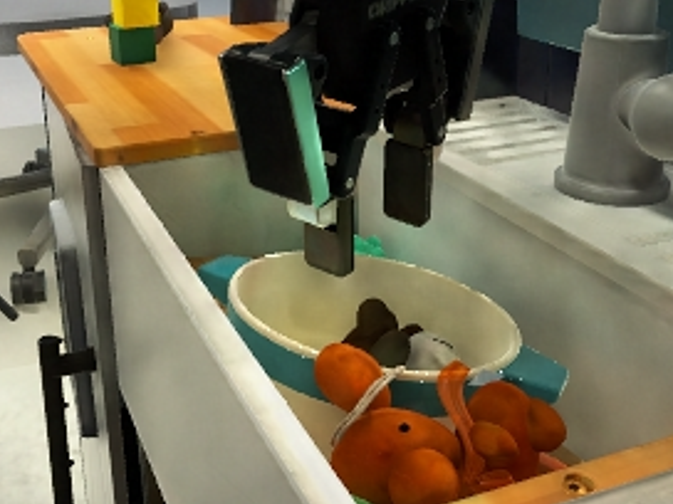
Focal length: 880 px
Depth-wise, which is further back, the surface at (33, 40) or the surface at (572, 33)?
surface at (33, 40)
Depth-wise, which is further back, the surface at (661, 431) or the surface at (122, 374)?
surface at (122, 374)
Depth-wise, which is further back, the surface at (429, 235) or the surface at (503, 50)?
surface at (503, 50)
More than 900 mm between the camera and the surface at (597, 431)? Reply YES or NO.
NO.
how far between the surface at (572, 33) and the surface at (429, 235)
Measure in millimetres. Just the number.
132
